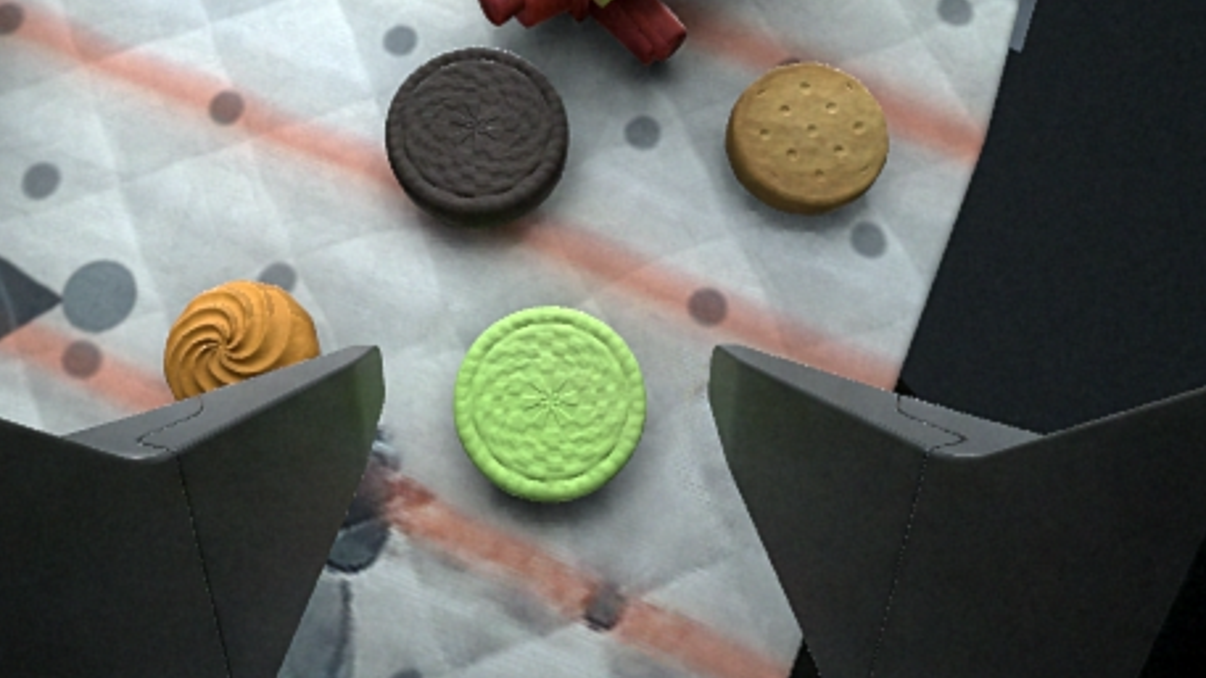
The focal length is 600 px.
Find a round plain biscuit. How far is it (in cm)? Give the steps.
Location: (793, 151)
Edges: (750, 84), (861, 195)
Span in the image = √((861 − 750)² + (195 − 84)²) = 157 px
True span ≈ 3.6 cm
Depth = focal length × true span ÷ span in the image = 600 × 3.6 ÷ 157 = 13.8 cm
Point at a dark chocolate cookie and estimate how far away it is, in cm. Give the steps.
Location: (497, 156)
Edges: (385, 138), (570, 138)
Span in the image = 570 − 385 = 185 px
True span ≈ 4.2 cm
Depth = focal length × true span ÷ span in the image = 600 × 4.2 ÷ 185 = 13.6 cm
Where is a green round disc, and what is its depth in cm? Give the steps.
Location: (566, 439)
Edges: (550, 306), (550, 500)
Span in the image = 500 − 306 = 194 px
True span ≈ 4.0 cm
Depth = focal length × true span ÷ span in the image = 600 × 4.0 ÷ 194 = 12.4 cm
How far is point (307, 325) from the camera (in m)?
0.13
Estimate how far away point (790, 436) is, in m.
0.08
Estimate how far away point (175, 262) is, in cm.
14.2
